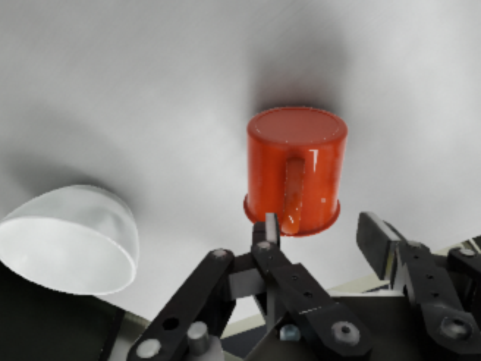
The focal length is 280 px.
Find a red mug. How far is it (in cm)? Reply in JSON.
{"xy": [311, 147], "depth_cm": 19.2}
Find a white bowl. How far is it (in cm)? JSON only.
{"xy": [97, 228], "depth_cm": 25.5}
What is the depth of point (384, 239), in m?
0.129
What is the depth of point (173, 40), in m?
0.215
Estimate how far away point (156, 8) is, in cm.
20.1
